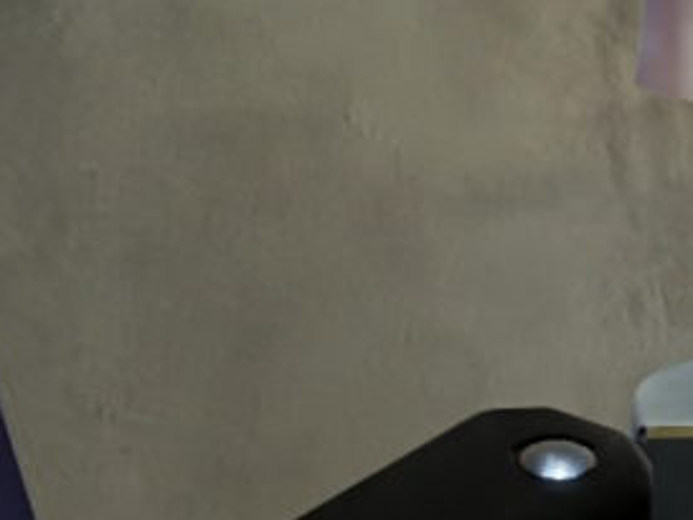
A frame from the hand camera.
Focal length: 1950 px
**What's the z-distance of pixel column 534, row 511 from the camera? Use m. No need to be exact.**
0.11

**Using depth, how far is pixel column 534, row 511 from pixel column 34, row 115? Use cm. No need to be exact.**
21

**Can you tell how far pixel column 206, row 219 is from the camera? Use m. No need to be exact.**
0.31

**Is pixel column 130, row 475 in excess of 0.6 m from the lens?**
no

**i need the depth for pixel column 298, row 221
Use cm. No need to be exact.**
31

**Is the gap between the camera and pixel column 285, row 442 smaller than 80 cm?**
yes

